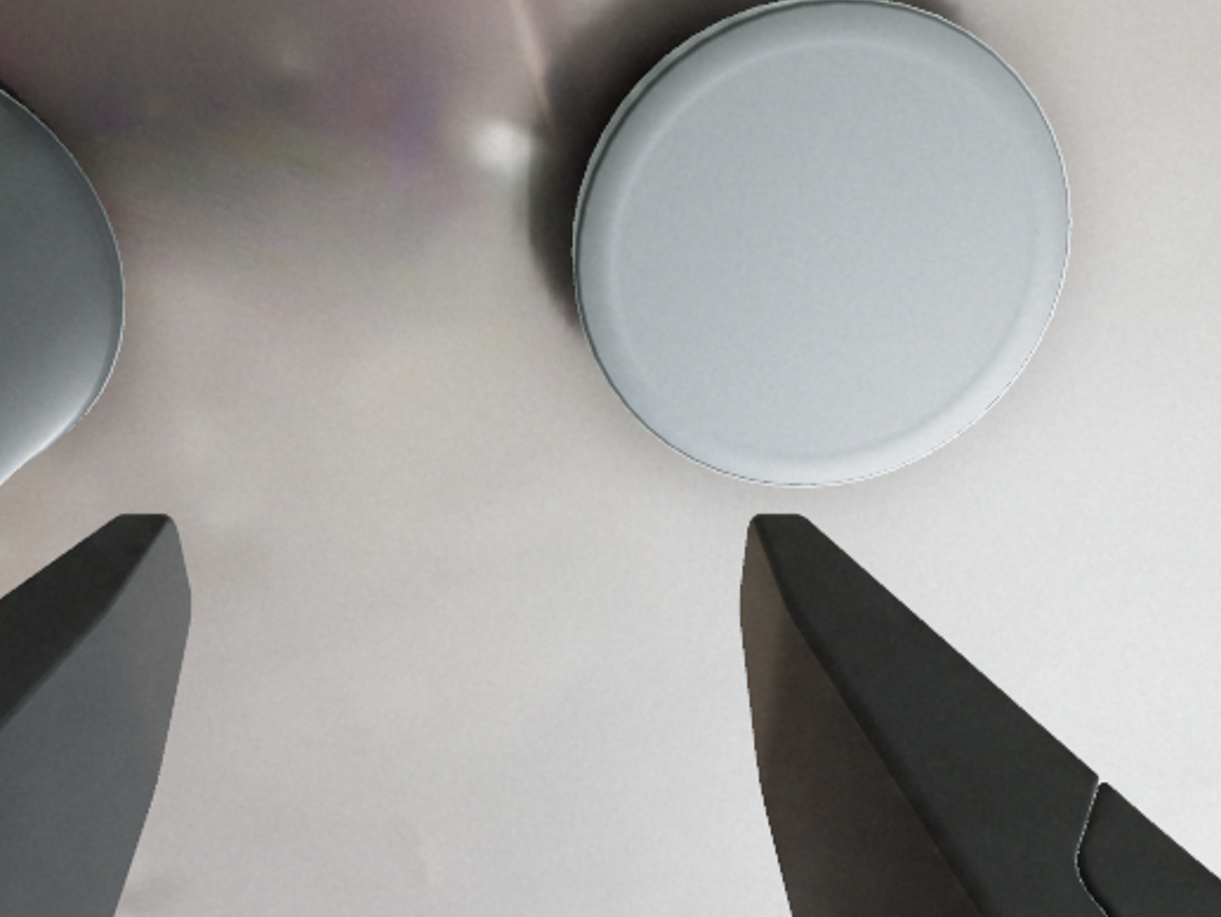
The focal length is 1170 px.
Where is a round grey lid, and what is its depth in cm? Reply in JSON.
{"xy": [743, 274], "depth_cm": 15.1}
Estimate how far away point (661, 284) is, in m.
0.152
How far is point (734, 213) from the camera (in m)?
0.149
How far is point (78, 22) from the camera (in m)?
0.151
